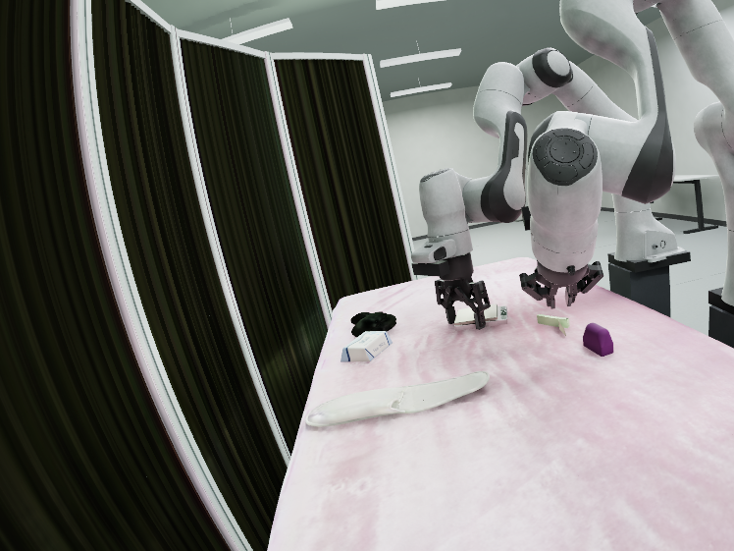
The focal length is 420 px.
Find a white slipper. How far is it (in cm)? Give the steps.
Position in the image: (415, 399)
Endpoints: (306, 416), (484, 385)
Size in the image = sqrt((484 - 306)^2 + (416 - 385)^2) = 181 px
Actual size ≈ 28.1 cm
Distance = focal length * actual size / size in the image = 420 * 28.1 / 181 = 65.2 cm
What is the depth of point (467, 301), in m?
0.871
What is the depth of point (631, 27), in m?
0.409
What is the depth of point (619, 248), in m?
1.112
